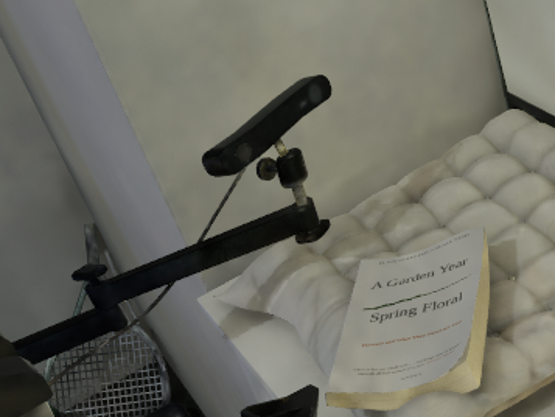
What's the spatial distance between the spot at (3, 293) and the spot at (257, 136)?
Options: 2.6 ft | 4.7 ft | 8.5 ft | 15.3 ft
4.7 ft
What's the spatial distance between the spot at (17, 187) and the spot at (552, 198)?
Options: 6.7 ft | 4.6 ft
4.6 ft
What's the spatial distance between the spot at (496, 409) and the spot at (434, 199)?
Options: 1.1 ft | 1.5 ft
1.1 ft
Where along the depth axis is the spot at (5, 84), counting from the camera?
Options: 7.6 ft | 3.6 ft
7.6 ft
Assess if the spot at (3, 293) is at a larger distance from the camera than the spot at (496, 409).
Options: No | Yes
Yes
